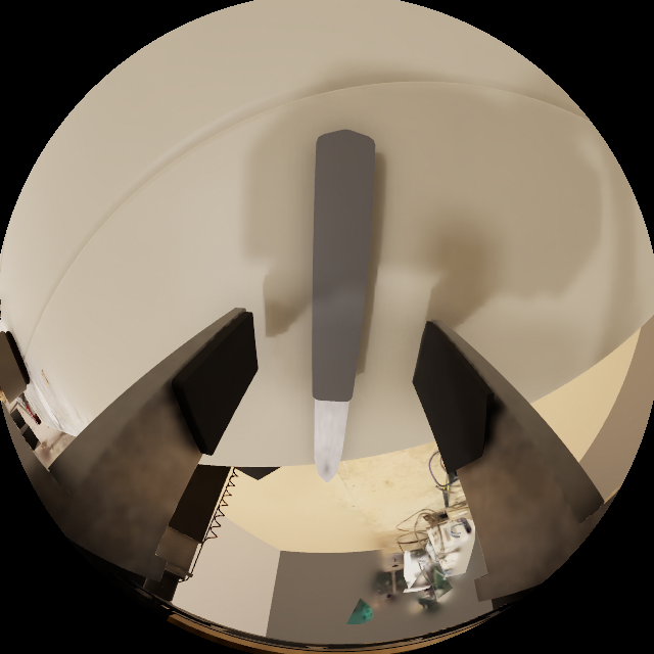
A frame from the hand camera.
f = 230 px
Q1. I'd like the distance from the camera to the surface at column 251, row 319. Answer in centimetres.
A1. 7.3 centimetres, roughly.

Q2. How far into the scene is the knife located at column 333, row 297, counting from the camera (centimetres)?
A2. 7.3 centimetres.

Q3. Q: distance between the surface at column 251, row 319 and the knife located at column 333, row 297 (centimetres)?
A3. Roughly 2.8 centimetres.

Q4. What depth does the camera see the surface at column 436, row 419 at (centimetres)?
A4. Somewhere near 5.5 centimetres.

